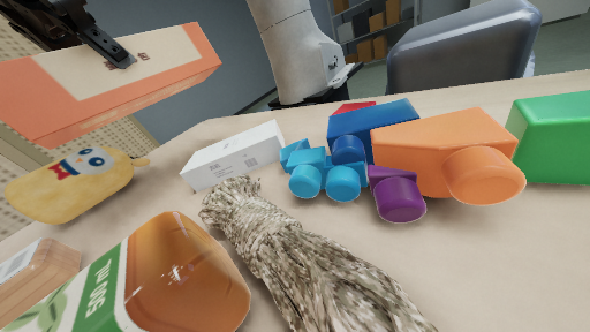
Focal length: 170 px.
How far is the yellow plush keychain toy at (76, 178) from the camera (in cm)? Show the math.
Real size ≈ 10.0 cm
Edges: (66, 155), (90, 207)
Apparent size = √((90 - 66)² + (207 - 155)²) = 57 px
Distance = focal length · real size / apparent size = 170 · 10.0 / 57 = 29.8 cm
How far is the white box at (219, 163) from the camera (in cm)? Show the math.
Real size ≈ 13.6 cm
Edges: (183, 178), (283, 137)
Apparent size = √((283 - 183)² + (178 - 137)²) = 108 px
Distance = focal length · real size / apparent size = 170 · 13.6 / 108 = 21.4 cm
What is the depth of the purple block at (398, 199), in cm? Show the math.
Real size ≈ 3.4 cm
Edges: (388, 167), (405, 222)
Apparent size = √((405 - 388)² + (222 - 167)²) = 58 px
Distance = focal length · real size / apparent size = 170 · 3.4 / 58 = 10.0 cm
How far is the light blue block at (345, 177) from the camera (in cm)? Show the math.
Real size ≈ 2.9 cm
Edges: (342, 201), (347, 163)
Apparent size = √((347 - 342)² + (201 - 163)²) = 38 px
Distance = focal length · real size / apparent size = 170 · 2.9 / 38 = 13.0 cm
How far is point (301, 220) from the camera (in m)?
0.14
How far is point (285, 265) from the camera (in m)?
0.08
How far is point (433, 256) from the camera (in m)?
0.09
